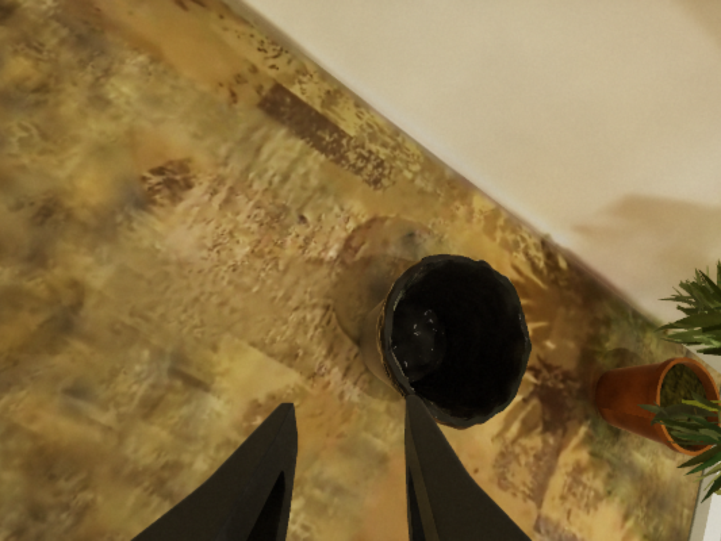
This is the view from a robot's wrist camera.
distant one of point x=95, y=467, the potted palm plant seen at x=671, y=391 - the potted palm plant seen at x=671, y=391
distant one of point x=190, y=437, point x=659, y=365 - point x=659, y=365
viewer distance to the black waste bin seen at x=460, y=357 - 0.87 m
viewer distance to point x=460, y=442 - 0.95 m
Distance (the black waste bin seen at x=460, y=357, the potted palm plant seen at x=671, y=391) - 0.50 m
point x=303, y=114 vs point x=199, y=429 closest - point x=199, y=429
point x=148, y=177 depth value - 0.83 m
